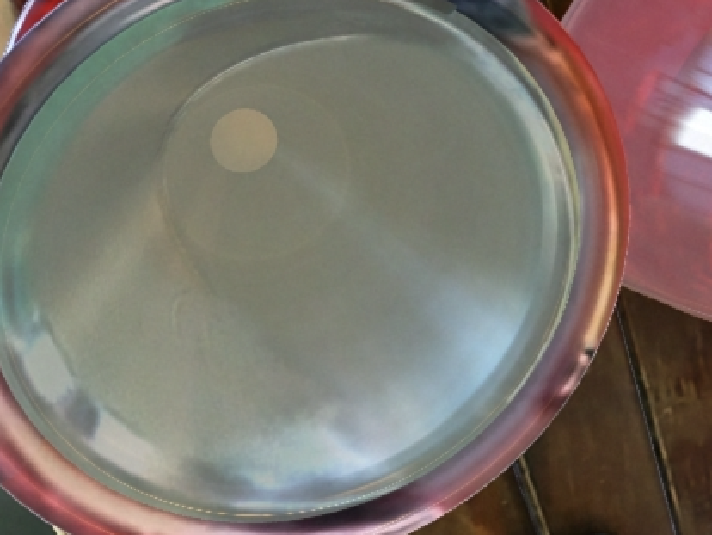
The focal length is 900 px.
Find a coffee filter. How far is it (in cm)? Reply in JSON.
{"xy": [362, 301], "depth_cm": 19.3}
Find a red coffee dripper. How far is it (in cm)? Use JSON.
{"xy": [12, 449], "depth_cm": 14.6}
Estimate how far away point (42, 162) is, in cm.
13.5
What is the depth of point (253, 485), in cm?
16.9
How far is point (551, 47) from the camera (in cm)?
14.4
